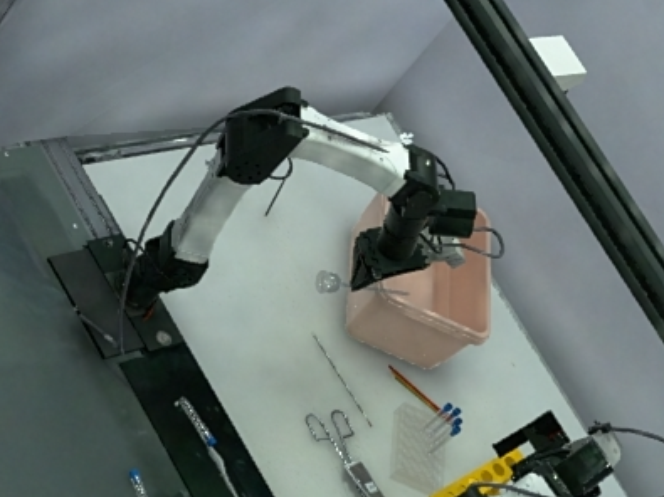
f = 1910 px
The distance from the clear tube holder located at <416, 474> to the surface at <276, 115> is two feet.
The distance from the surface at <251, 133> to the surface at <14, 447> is two feet.
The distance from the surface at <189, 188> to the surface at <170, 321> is one foot.
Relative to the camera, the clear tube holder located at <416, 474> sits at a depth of ten feet.
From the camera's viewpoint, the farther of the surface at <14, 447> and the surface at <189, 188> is the surface at <189, 188>.
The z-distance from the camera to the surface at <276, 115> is eight feet.
